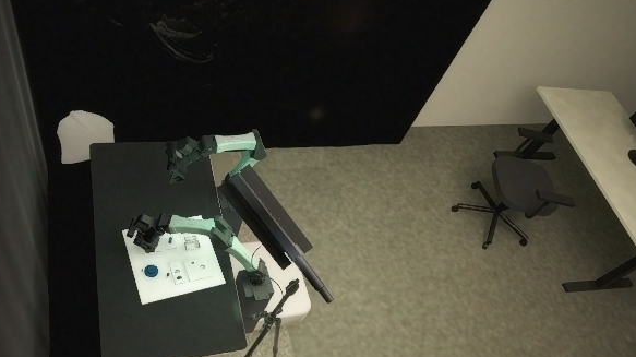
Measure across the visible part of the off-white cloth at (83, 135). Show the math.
Actual size ≈ 32.7 cm
Edge pixels: (60, 139), (113, 130)
Size in the image = √((113 - 60)² + (139 - 130)²) = 54 px
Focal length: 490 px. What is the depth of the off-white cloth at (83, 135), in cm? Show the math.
Distance from the camera = focal length · actual size / size in the image = 490 · 32.7 / 54 = 296.7 cm
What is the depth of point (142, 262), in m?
2.244
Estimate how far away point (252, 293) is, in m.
2.305
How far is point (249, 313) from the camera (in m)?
2.487
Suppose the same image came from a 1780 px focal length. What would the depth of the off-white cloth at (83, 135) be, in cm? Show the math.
Distance from the camera = focal length · actual size / size in the image = 1780 · 32.7 / 54 = 1077.9 cm
